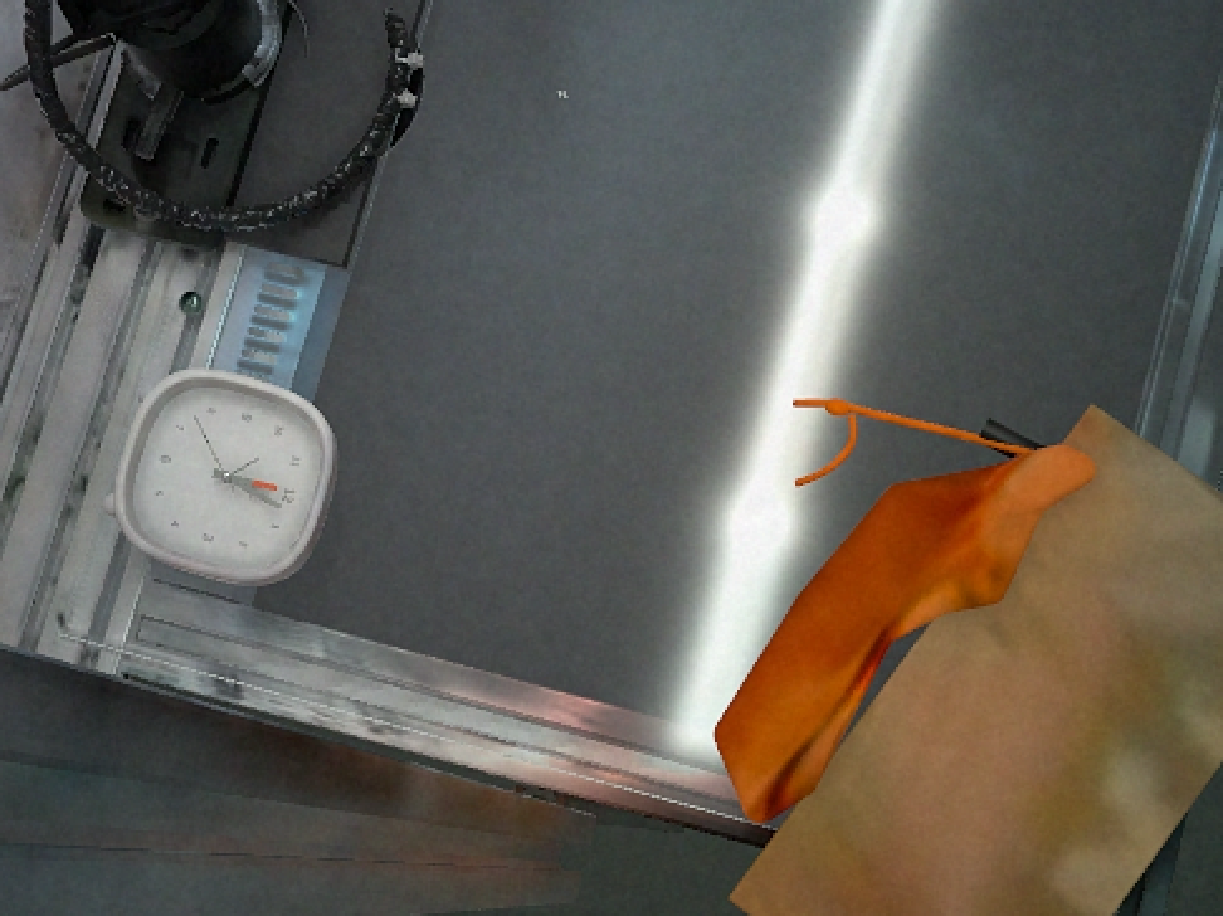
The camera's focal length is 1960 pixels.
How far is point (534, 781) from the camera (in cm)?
88.4
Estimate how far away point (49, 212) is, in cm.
94.5
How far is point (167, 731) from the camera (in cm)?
30.7
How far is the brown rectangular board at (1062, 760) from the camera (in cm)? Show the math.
True span ≈ 13.4 cm
Endpoints: (911, 650), (1167, 837)
Span in the image = √((1167 - 911)² + (837 - 650)²) = 317 px
Distance = focal length · true span / span in the image = 1960 · 13.4 / 317 = 82.9 cm
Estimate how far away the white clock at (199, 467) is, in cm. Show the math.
True span ≈ 9.3 cm
Endpoints: (126, 444), (326, 509)
Span in the image = √((326 - 126)² + (509 - 444)²) = 210 px
Distance = focal length · true span / span in the image = 1960 · 9.3 / 210 = 86.8 cm
